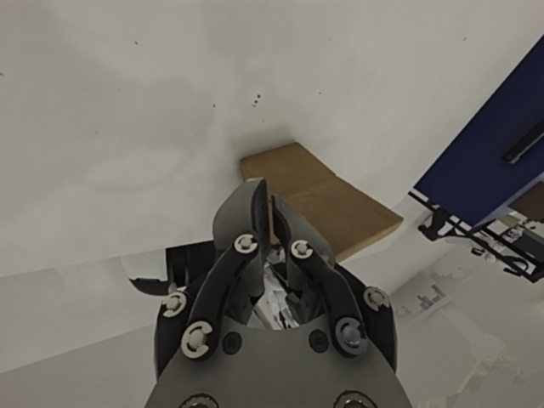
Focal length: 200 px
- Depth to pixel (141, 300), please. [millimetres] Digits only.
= 1515
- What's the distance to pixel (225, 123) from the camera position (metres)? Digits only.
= 0.201
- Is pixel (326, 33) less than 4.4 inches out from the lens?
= no
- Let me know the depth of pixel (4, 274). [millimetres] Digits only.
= 199
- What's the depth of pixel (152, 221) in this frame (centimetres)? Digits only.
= 23.7
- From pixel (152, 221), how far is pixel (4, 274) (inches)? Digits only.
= 5.5
